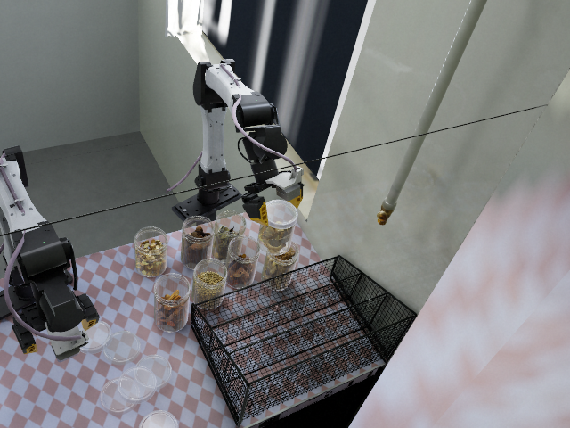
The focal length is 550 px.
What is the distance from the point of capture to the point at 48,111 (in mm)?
2734

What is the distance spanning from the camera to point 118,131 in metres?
3.026

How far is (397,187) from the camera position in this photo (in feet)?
3.498

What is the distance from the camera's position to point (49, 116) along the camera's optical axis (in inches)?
108.41

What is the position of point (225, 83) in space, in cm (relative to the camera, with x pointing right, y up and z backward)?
(-13.9, 30.6, -129.9)

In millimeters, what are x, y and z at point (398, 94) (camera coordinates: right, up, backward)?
(236, 249, -1150)

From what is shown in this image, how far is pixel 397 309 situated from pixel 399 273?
94 millimetres

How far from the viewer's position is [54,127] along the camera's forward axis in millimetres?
2815

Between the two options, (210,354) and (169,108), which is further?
(169,108)

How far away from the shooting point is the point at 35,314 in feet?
3.460

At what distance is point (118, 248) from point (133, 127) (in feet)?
5.526

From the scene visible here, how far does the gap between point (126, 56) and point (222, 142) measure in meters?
1.476

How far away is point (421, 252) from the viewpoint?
3.930 feet

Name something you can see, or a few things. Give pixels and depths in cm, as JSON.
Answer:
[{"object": "black wire rack", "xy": [241, 416], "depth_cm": 118.5}, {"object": "clear plastic lid", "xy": [125, 346], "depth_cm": 130.7}]

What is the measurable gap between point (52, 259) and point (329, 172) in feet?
2.477

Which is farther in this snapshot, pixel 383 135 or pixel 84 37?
pixel 84 37

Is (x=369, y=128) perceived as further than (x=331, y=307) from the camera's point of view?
No

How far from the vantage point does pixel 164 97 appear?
2.565m
